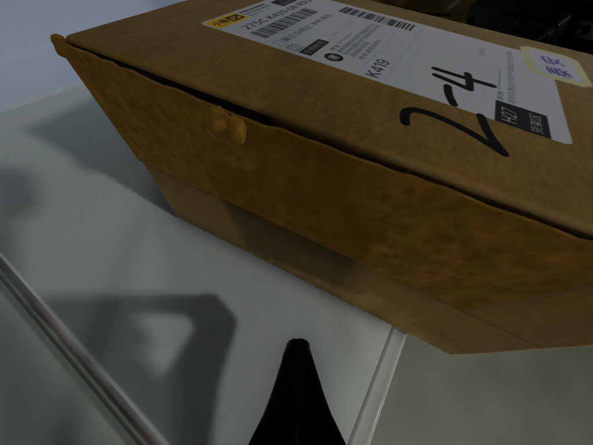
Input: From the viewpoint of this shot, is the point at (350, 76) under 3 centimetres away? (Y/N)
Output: N
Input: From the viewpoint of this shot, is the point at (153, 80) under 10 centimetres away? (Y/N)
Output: Y
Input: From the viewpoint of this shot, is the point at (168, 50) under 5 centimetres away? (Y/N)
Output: N
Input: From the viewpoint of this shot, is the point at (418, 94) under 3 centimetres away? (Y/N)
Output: N
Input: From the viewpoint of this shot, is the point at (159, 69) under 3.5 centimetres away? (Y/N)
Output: N
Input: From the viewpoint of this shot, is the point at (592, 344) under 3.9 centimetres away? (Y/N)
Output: N
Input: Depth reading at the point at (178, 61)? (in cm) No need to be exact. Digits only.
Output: 7
